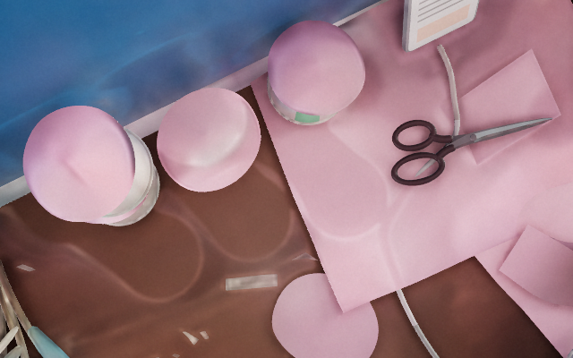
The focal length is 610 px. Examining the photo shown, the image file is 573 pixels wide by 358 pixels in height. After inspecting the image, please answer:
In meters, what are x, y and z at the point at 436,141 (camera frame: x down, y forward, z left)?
(-0.032, 0.529, -0.131)

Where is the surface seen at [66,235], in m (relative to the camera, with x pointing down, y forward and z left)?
(0.050, 0.533, 0.193)

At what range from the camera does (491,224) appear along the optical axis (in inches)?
20.85

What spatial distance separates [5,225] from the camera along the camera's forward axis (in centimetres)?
53.3

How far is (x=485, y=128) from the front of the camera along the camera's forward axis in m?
0.53

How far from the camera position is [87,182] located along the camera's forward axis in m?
0.38

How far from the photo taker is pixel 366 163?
53.3 centimetres

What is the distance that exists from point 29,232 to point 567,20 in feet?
1.69

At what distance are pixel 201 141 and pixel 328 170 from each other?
12.8cm

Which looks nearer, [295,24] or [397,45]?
[295,24]

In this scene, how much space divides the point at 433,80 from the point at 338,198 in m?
0.14

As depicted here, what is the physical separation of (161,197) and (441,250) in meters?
0.25

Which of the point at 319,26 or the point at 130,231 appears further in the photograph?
the point at 130,231

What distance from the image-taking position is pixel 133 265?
531mm

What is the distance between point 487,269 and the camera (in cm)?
52.8

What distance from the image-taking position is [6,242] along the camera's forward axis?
53.2cm
